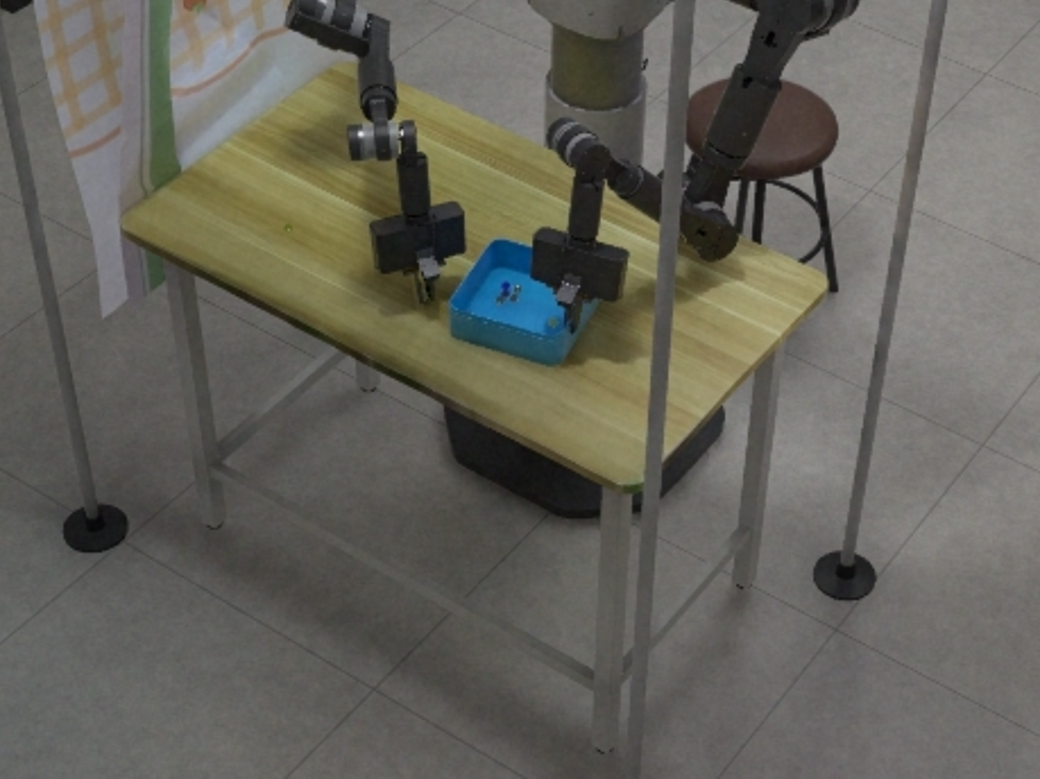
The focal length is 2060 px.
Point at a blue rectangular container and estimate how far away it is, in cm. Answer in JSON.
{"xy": [465, 320], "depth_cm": 319.5}
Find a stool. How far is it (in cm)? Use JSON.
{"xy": [794, 130], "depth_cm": 416.3}
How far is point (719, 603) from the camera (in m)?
3.840
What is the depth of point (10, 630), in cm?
368.5
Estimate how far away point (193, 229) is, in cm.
338.5
